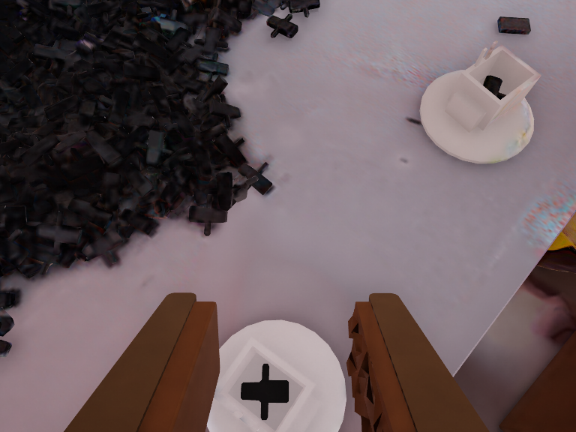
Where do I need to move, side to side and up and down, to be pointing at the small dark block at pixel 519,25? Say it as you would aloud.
right by eight centimetres, up by five centimetres
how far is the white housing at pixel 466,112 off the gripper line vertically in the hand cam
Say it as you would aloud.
up by three centimetres
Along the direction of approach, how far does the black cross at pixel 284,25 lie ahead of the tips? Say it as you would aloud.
ten centimetres
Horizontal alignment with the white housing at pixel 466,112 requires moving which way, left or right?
right
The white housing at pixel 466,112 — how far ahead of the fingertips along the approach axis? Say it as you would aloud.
seven centimetres
